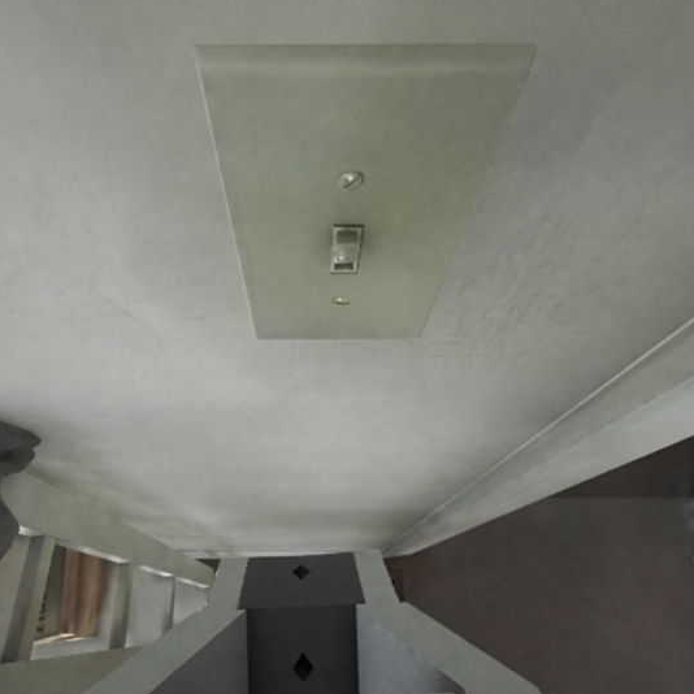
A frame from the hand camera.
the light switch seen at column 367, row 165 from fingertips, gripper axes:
Right: 18 mm, up: 95 mm and forward: 35 mm.
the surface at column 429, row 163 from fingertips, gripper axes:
Right: 36 mm, up: 96 mm and forward: 34 mm.
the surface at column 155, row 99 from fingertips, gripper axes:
Left: 38 mm, up: 108 mm and forward: 26 mm.
